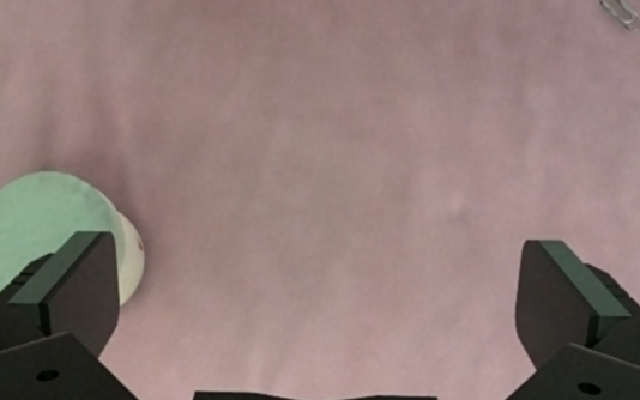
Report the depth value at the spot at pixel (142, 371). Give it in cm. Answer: 29.4 centimeters from the camera.
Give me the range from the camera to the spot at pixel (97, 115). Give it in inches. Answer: About 12.7 inches from the camera.
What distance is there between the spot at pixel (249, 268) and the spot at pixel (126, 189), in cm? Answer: ~6.7 centimeters
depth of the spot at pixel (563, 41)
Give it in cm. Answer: Approximately 31.8 centimeters.
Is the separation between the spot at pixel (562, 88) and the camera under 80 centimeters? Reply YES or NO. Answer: YES.
